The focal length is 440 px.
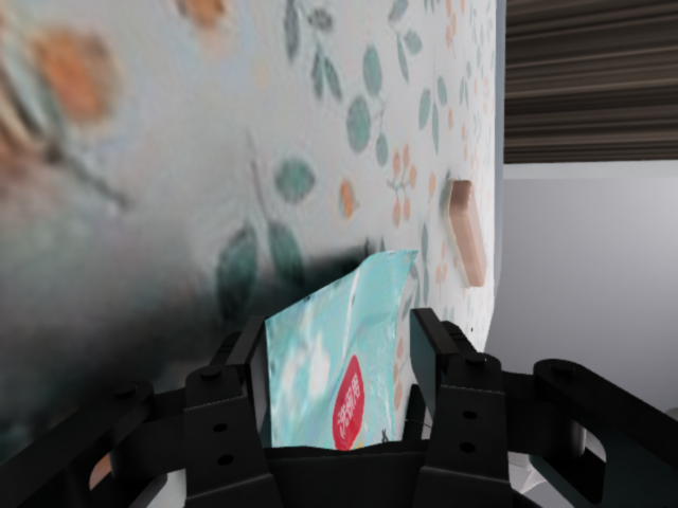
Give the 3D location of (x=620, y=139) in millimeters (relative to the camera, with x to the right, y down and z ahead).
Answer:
(1021, -417, 1615)

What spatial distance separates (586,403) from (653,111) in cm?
182.6

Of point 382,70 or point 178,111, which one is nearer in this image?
point 178,111

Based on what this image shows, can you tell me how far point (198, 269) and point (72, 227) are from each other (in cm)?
4.3

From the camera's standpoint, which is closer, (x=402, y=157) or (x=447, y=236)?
(x=402, y=157)

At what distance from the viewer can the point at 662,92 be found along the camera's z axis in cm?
146.3

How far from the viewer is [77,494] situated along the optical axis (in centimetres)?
8.1

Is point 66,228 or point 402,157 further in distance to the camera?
point 402,157

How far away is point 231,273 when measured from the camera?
0.153 meters

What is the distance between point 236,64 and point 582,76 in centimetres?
169.9

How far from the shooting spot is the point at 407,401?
36.9 centimetres

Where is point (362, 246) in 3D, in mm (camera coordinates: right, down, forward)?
(14, -5, 260)

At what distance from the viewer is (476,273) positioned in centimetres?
54.4

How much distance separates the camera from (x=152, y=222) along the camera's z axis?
0.398ft

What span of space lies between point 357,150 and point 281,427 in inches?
6.12

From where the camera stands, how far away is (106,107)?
10.7cm

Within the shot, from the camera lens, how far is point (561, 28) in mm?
1431
